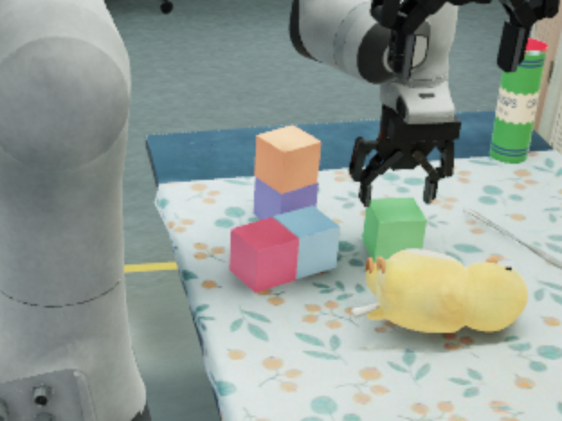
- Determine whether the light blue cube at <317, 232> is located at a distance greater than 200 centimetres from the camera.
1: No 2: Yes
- 1
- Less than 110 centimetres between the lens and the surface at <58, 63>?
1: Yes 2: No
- 1
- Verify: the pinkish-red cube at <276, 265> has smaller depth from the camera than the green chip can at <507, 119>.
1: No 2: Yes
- 2
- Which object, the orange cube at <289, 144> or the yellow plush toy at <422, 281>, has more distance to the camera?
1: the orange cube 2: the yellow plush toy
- 1
